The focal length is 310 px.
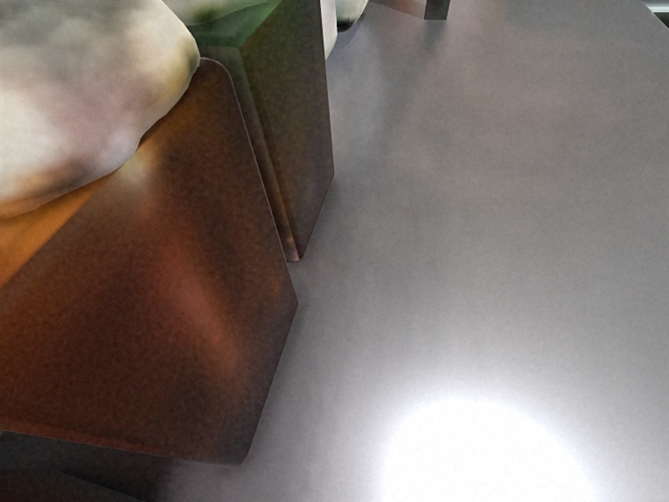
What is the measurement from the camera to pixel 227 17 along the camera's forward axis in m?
0.11

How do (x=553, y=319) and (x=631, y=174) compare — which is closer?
(x=553, y=319)

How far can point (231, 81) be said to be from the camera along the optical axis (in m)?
0.08

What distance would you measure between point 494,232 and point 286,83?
158 mm

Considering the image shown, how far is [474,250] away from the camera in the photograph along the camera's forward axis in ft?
0.66

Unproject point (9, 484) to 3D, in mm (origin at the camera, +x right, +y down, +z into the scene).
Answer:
(-111, 80, 107)

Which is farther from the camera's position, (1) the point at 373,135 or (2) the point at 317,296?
(1) the point at 373,135

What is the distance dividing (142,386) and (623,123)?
1.224 feet

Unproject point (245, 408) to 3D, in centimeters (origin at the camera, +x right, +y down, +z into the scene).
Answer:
(-3.6, 6.4, 12.8)

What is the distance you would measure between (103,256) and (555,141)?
1.029 feet

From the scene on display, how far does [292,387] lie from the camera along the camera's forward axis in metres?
0.16

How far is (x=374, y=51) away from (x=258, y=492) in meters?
0.42

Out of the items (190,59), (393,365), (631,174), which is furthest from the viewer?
(631,174)

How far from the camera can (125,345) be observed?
0.06 m

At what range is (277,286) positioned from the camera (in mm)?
143

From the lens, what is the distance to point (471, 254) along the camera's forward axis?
0.653ft

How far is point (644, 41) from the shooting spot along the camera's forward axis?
0.34 m
